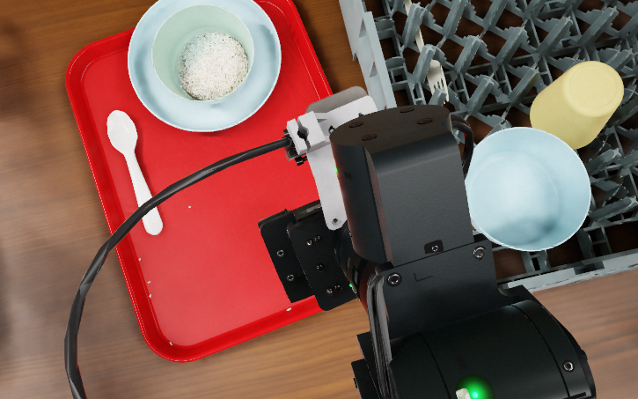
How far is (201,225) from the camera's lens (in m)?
0.668

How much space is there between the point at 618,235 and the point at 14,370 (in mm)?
709

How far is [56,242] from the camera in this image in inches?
26.44

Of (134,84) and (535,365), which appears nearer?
(535,365)

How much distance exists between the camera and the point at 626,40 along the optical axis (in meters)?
0.696

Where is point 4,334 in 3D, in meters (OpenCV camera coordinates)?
(-0.360, 0.154, 0.649)

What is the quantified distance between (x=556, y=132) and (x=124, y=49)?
525mm

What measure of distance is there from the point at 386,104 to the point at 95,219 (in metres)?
0.370

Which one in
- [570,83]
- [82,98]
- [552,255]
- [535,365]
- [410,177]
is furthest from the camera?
[82,98]

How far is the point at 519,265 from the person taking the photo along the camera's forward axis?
0.656 meters

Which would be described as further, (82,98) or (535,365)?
(82,98)

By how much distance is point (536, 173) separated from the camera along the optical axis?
577 millimetres

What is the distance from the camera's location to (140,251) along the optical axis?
2.175 ft

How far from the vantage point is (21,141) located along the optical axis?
0.701 metres

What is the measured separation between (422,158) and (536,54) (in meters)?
0.542

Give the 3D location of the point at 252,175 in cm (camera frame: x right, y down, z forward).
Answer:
(-8.0, -2.9, 68.1)

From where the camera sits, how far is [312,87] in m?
0.705
